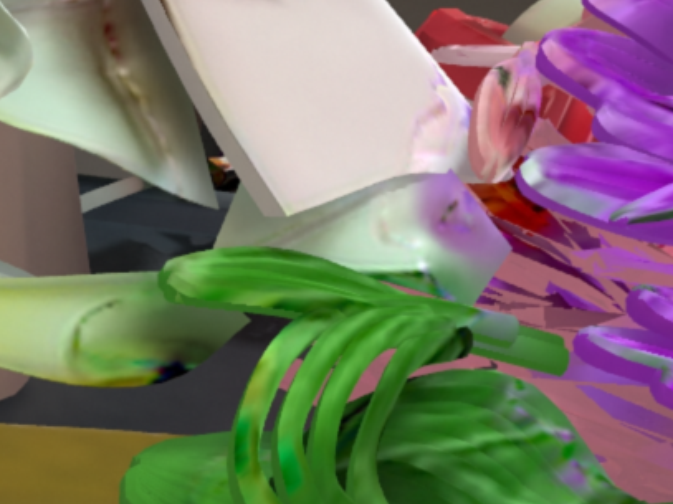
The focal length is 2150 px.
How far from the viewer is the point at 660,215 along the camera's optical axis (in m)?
0.515

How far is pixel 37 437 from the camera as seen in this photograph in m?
0.581

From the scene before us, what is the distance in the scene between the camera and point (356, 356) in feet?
1.577

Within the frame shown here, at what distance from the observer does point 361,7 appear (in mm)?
579

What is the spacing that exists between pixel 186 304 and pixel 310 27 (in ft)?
0.345

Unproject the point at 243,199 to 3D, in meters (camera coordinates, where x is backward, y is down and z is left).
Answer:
(-0.520, -0.013, 0.022)

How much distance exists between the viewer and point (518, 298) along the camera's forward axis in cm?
57.7

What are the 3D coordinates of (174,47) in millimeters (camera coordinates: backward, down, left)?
(-521, -50, 39)

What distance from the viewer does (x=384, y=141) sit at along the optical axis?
54.5 cm

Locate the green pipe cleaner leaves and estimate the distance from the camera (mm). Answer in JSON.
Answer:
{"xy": [427, 461], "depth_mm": 489}

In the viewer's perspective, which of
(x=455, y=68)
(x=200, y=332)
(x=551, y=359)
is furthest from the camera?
(x=455, y=68)

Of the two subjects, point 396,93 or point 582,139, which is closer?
point 396,93

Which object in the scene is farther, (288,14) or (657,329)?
(288,14)

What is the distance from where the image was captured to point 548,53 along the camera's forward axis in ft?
1.816

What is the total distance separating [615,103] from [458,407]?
100mm

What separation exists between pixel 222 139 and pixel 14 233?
0.412 ft

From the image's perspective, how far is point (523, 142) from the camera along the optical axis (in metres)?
0.546

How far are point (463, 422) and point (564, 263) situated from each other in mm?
117
